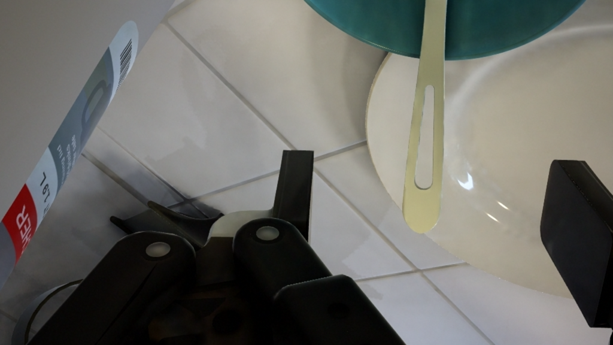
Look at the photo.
Work out how far the spoon at (420, 219) is from the camera's viewpoint. I need it in inches. Tell me briefly.
=> Close to 8.9 inches.
Can you tell how far point (427, 47) is from the camera? I need it in inches. Answer in a sentence.
=> I'd estimate 8.4 inches.
Nearer to camera: point (432, 212), or point (494, 123)? Tell me briefly.
=> point (432, 212)
